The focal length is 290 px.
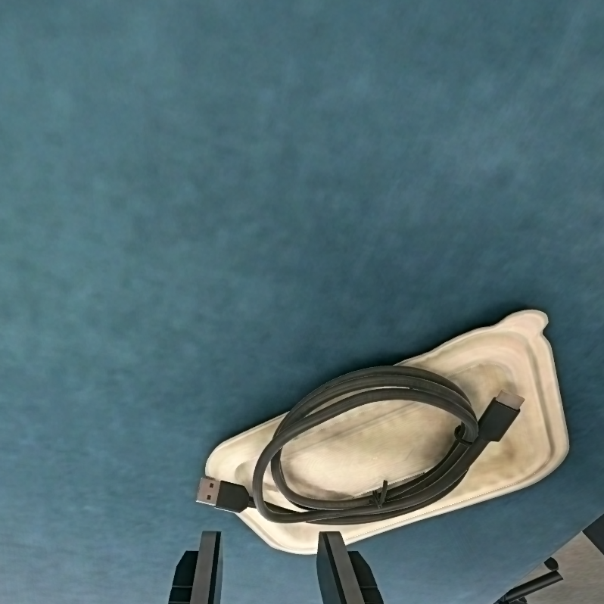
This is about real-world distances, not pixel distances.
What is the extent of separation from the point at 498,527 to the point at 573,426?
0.311 feet

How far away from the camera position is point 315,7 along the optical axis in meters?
0.097

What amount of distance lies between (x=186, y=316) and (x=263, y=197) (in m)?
0.062

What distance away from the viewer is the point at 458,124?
118 millimetres

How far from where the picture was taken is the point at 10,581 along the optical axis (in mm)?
185

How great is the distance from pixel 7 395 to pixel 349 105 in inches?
8.18

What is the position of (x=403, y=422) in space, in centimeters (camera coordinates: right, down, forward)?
(4.9, 6.6, 16.7)

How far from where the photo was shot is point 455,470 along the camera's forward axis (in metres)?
0.163

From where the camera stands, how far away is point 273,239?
0.396 feet

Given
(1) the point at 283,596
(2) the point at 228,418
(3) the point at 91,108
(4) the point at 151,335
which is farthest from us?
(1) the point at 283,596

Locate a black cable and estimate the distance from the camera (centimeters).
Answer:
(357, 508), 18.0 centimeters

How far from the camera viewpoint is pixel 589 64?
12.0 centimetres

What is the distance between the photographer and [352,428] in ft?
0.547

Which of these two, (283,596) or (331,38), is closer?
(331,38)

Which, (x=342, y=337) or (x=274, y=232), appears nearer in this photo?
(x=274, y=232)

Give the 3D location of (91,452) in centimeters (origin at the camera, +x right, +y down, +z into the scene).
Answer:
(-12.9, 9.1, 14.7)

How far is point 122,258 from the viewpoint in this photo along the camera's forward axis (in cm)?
11.1

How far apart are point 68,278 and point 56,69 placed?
0.242 ft
